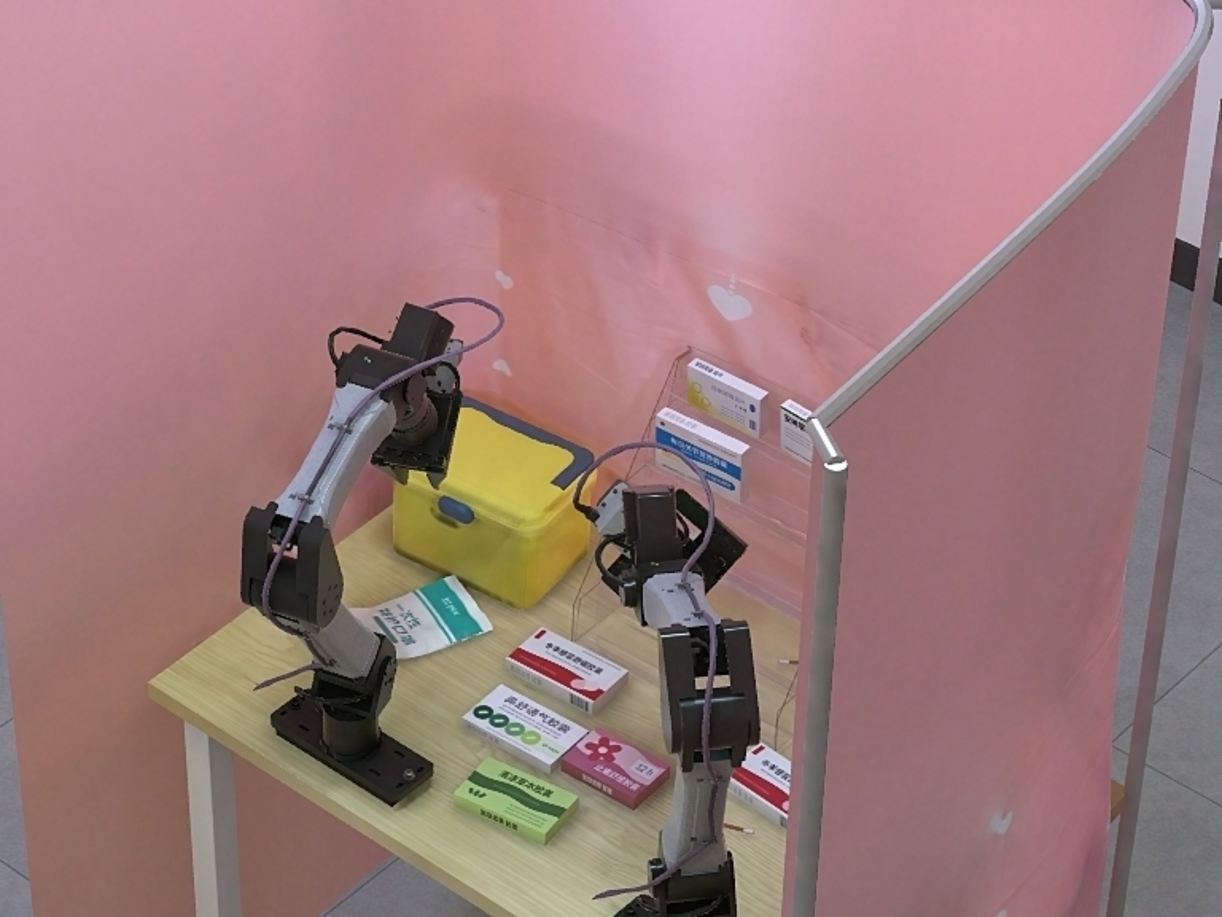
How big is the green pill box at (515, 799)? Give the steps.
Actual size: about 12.5 cm
Endpoints: (466, 778), (565, 822)
Apparent size = sqrt((565 - 466)^2 + (822 - 778)^2) = 108 px
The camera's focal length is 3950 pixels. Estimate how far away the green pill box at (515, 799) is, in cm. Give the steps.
Depth = focal length * actual size / apparent size = 3950 * 12.5 / 108 = 457.2 cm
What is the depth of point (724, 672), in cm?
399.0
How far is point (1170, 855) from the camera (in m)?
5.43
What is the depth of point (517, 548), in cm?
462.4
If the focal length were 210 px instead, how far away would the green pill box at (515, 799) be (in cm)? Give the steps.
Depth = focal length * actual size / apparent size = 210 * 12.5 / 108 = 24.3 cm
